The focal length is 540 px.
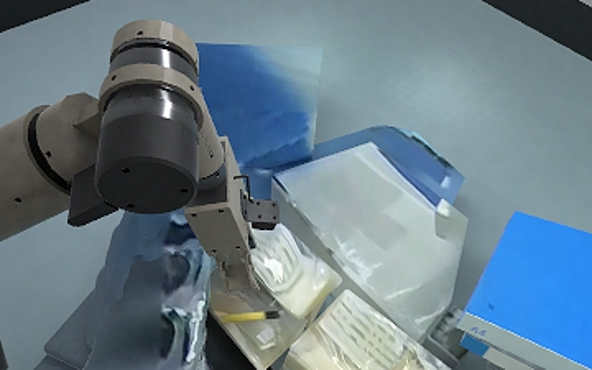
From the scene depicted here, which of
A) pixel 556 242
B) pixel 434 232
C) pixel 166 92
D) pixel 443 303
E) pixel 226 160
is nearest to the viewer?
pixel 166 92

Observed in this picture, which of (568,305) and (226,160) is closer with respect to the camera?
(226,160)

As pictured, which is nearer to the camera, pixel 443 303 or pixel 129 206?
pixel 129 206

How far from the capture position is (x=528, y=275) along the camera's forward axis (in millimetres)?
619

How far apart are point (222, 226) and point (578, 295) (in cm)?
42.5

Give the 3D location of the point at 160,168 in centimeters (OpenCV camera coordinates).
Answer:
(-7.5, -0.9, 31.5)

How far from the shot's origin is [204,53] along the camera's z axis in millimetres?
953

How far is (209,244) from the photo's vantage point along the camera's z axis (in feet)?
1.71

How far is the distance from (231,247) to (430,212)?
1.310ft

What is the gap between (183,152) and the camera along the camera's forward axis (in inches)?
12.79

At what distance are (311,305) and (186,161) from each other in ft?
1.34

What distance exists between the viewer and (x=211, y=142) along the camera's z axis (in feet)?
1.47

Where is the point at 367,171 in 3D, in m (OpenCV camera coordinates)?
(0.116, -0.021, 0.867)

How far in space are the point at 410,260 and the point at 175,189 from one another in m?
0.51

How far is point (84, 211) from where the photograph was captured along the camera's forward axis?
13.49 inches

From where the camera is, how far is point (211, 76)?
36.52 inches

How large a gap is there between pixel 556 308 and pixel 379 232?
28.0cm

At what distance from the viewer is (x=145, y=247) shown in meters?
0.69

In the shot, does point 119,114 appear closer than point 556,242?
Yes

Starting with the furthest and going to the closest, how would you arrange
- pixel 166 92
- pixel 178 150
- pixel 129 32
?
pixel 129 32 > pixel 166 92 > pixel 178 150

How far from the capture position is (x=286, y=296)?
2.237 ft

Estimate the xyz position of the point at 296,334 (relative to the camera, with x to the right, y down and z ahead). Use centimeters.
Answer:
(0.2, 20.1, 72.0)

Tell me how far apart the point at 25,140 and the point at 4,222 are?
0.227ft
